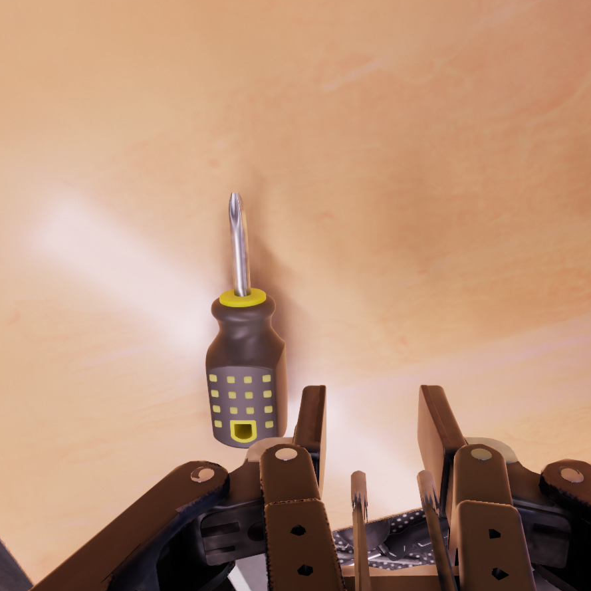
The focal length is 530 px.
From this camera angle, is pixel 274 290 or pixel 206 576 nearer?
pixel 206 576

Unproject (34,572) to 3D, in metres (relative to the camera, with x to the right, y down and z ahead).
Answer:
(-0.132, 0.141, 0.278)

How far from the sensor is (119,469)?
0.25 meters

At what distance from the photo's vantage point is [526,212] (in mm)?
196

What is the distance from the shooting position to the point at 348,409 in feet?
0.76

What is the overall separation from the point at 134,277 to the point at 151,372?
4.2cm

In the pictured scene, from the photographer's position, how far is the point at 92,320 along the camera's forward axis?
0.23m

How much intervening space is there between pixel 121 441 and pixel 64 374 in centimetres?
3.9

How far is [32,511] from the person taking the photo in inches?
10.41

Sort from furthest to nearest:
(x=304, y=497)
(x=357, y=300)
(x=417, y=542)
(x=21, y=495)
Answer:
(x=417, y=542) → (x=21, y=495) → (x=357, y=300) → (x=304, y=497)

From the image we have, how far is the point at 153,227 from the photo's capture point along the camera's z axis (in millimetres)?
212

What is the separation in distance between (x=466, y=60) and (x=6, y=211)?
0.584 ft

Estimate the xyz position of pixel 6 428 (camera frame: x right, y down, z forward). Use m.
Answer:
(-0.128, 0.060, 0.250)

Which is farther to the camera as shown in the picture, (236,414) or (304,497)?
(236,414)

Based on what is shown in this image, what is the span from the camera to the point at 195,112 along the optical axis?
0.646ft

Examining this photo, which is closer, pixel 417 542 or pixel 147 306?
pixel 147 306

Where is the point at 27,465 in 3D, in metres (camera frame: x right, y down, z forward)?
(-0.123, 0.079, 0.255)

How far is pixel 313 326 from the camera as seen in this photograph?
0.719 feet

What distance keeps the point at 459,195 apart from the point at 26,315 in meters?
0.18

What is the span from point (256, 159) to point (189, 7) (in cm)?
5.2

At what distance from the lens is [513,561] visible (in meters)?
0.09

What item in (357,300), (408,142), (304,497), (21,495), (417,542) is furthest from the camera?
(417,542)

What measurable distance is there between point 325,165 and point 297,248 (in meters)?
0.03
